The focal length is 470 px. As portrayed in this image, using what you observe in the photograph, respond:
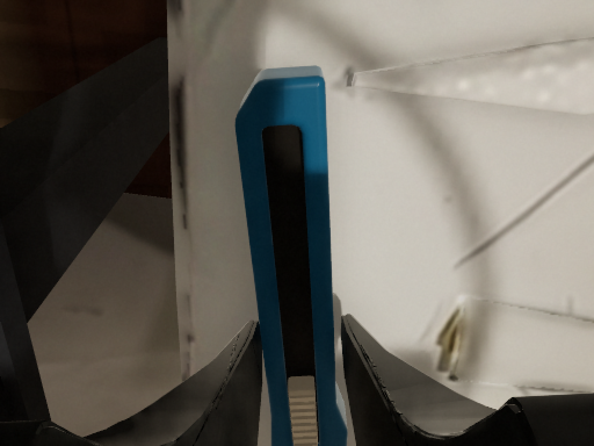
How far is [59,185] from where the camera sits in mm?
227

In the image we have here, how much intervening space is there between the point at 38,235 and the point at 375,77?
17.1 cm

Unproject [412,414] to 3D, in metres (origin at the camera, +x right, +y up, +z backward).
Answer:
(0.017, -0.029, -0.071)

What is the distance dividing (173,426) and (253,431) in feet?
0.19

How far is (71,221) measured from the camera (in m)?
0.24

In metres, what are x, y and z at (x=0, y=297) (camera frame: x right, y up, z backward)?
(-0.091, -0.023, -0.146)

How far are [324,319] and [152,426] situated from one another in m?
0.06

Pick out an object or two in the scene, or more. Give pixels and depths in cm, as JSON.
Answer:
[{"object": "blue utility knife", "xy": [270, 168], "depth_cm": 11.1}]

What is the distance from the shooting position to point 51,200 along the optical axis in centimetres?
22.0

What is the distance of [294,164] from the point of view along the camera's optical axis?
0.11 meters

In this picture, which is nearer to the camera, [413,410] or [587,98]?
[413,410]

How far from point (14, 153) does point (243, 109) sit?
0.613 ft

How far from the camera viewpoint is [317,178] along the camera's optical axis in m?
0.11

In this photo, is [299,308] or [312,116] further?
[299,308]

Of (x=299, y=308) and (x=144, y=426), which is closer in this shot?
(x=144, y=426)

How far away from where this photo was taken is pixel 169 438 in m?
0.07

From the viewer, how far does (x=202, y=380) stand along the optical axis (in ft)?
0.31

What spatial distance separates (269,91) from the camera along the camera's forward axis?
0.320ft
